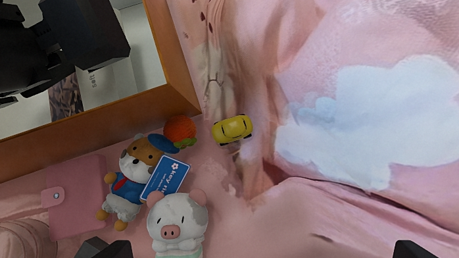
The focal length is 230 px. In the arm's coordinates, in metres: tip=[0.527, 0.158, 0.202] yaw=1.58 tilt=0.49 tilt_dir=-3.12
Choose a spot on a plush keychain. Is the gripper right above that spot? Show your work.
Plush keychain: at (140, 171)
Where the gripper would land: (257, 191)
Offset right in the picture ≈ -0.133 m
Offset up in the picture ≈ 0.026 m
Picture right, in the arm's axes = (cos(yaw), sin(yaw)) = (cos(1.58), sin(1.58)) = (-0.009, 1.000)
Picture up, in the arm's axes = (-sin(yaw), cos(yaw)) = (-1.000, -0.009)
Move = offset right · picture right + offset up · picture up = -0.133 · (-0.009, 1.000) + 0.026 · (-1.000, -0.009) = (-0.025, -0.133) m
Goal = tip + move = (0.527, 0.158) + (-0.025, -0.133) = (0.502, 0.025) m
Length of the move = √((-0.025)² + (-0.133)²) = 0.135 m
Lined up (within 0.02 m)? 0.135 ≥ 0.02, so no
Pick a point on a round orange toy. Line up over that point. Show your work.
Round orange toy: at (183, 137)
Where the gripper would land: (257, 191)
Offset right in the picture ≈ -0.087 m
Offset up in the picture ≈ 0.066 m
Picture right, in the arm's axes = (cos(yaw), sin(yaw)) = (cos(1.58), sin(1.58)) = (-0.009, 1.000)
Picture up, in the arm's axes = (-sin(yaw), cos(yaw)) = (-1.000, -0.009)
Move = offset right · picture right + offset up · picture up = -0.087 · (-0.009, 1.000) + 0.066 · (-1.000, -0.009) = (-0.065, -0.088) m
Goal = tip + move = (0.527, 0.158) + (-0.065, -0.088) = (0.462, 0.070) m
Length of the move = √((-0.065)² + (-0.088)²) = 0.109 m
Lined up before moving (within 0.02 m)? 0.109 ≥ 0.02, so no
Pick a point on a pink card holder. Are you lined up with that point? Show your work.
Pink card holder: at (68, 195)
Where the gripper would land: (257, 191)
Offset right in the picture ≈ -0.231 m
Offset up in the picture ≈ -0.003 m
Picture right, in the arm's axes = (cos(yaw), sin(yaw)) = (cos(1.58), sin(1.58)) = (-0.009, 1.000)
Picture up, in the arm's axes = (-sin(yaw), cos(yaw)) = (-1.000, -0.009)
Move = offset right · picture right + offset up · picture up = -0.231 · (-0.009, 1.000) + (-0.003) · (-1.000, -0.009) = (0.005, -0.231) m
Goal = tip + move = (0.527, 0.158) + (0.005, -0.231) = (0.532, -0.073) m
Length of the move = √(0.005² + (-0.231)²) = 0.231 m
Lined up (within 0.02 m)? 0.231 ≥ 0.02, so no
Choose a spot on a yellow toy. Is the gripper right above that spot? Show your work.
Yellow toy: at (241, 123)
Where the gripper would land: (257, 191)
Offset right in the picture ≈ -0.020 m
Offset up in the picture ≈ 0.084 m
Picture right, in the arm's axes = (cos(yaw), sin(yaw)) = (cos(1.58), sin(1.58)) = (-0.009, 1.000)
Picture up, in the arm's axes = (-sin(yaw), cos(yaw)) = (-1.000, -0.009)
Move = offset right · picture right + offset up · picture up = -0.020 · (-0.009, 1.000) + 0.084 · (-1.000, -0.009) = (-0.084, -0.021) m
Goal = tip + move = (0.527, 0.158) + (-0.084, -0.021) = (0.443, 0.137) m
Length of the move = √((-0.084)² + (-0.021)²) = 0.087 m
Lined up (within 0.02 m)? 0.087 ≥ 0.02, so no
